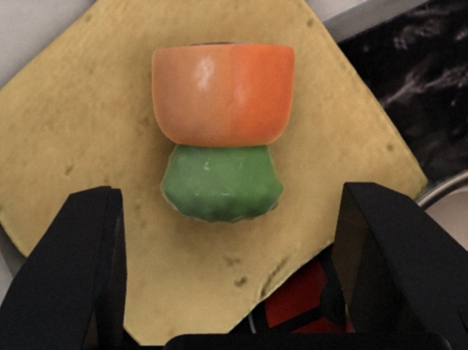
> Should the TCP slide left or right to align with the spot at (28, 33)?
Left
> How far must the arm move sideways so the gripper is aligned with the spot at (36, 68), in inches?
Left by 2.2 inches
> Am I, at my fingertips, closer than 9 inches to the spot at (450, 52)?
Yes
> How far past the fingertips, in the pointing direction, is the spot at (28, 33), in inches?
3.1 inches
